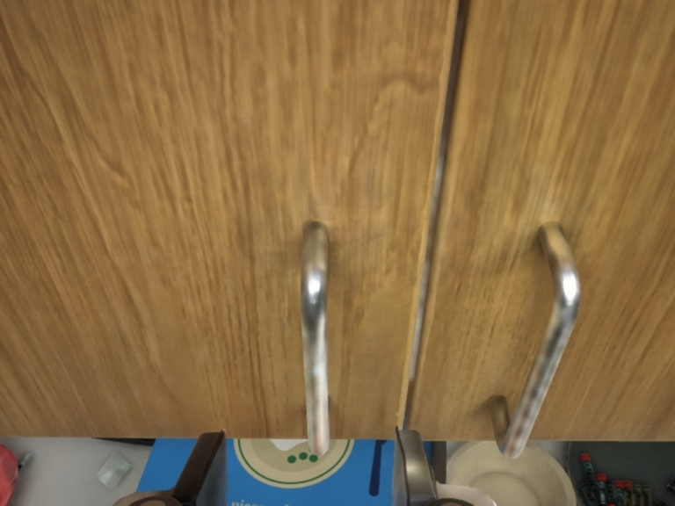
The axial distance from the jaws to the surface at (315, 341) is 4.0 centimetres.
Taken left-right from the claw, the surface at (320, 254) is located 0.2 centimetres to the right.
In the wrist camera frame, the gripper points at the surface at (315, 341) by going up.
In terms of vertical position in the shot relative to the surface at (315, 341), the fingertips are further down.
